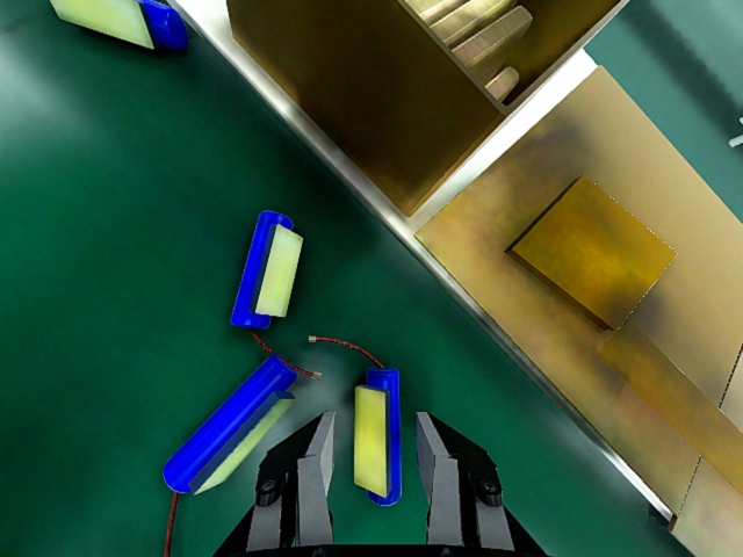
range to the cardboard mat located at <541, 167> from gripper tips: 24 cm
lateral move to align with the point at <634, 369>: right: 21 cm
the point at <408, 386> offset from gripper (L/R): right: 2 cm
fingertips to the point at <579, 92>: 35 cm
gripper-frame vertical shift to the point at <634, 369>: up: 2 cm
Cam view up-or-down from the gripper axis for the point at <408, 386>: up
